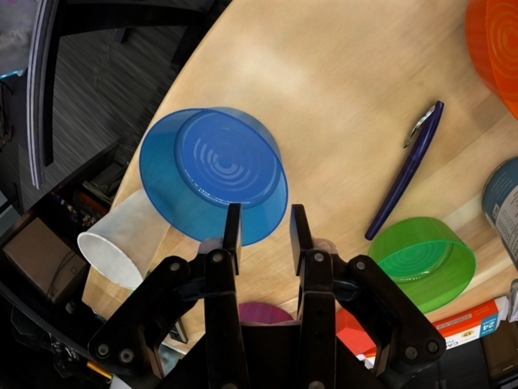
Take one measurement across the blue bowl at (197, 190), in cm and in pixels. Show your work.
Actual size ~ 12.1 cm
Opposite edges: (140, 176), (285, 176)
Size in the image = 285 - 140 = 145 px
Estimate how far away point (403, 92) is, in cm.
15.3
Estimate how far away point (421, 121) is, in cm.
15.4
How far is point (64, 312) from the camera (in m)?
1.007
